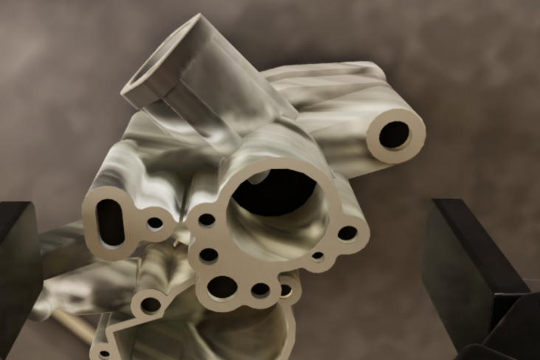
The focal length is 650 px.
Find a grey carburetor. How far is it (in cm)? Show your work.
Location: (215, 184)
Opposite edges: (109, 151), (319, 272)
Size in the image = √((319 − 109)² + (272 − 151)²) = 242 px
Real size ≈ 5.9 cm
Distance from the camera = focal length × real size / size in the image = 650 × 5.9 / 242 = 15.8 cm
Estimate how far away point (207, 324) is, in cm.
20.2
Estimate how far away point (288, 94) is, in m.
0.19
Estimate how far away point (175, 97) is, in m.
0.15
